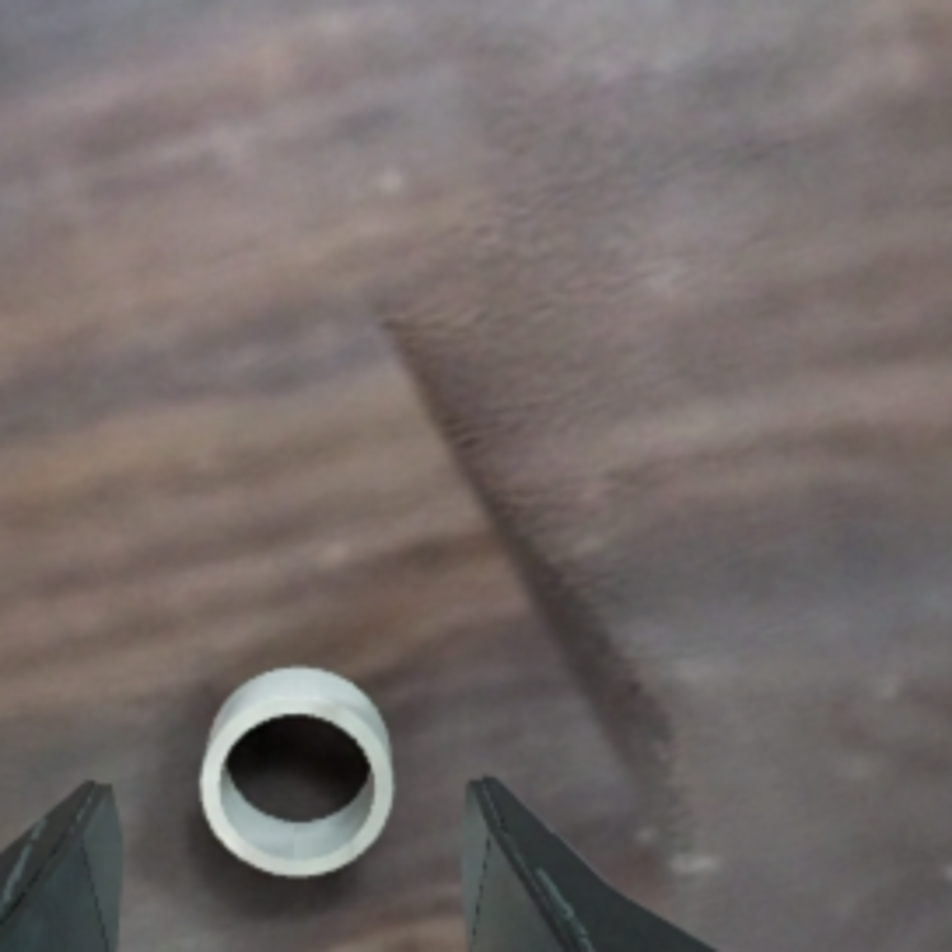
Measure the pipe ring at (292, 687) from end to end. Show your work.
True size ≈ 2.3 cm
Opposite edges: (295, 668), (295, 875)
Size in pixels = 875 − 668 = 207 px
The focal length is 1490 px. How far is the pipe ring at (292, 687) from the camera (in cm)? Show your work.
Depth = focal length × true size ÷ size in pixels = 1490 × 2.3 ÷ 207 = 16.6 cm
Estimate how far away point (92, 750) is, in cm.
17.5
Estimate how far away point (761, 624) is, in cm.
16.9
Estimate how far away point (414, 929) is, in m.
0.179
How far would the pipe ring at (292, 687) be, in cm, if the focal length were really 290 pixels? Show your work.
Depth = focal length × true size ÷ size in pixels = 290 × 2.3 ÷ 207 = 3.2 cm
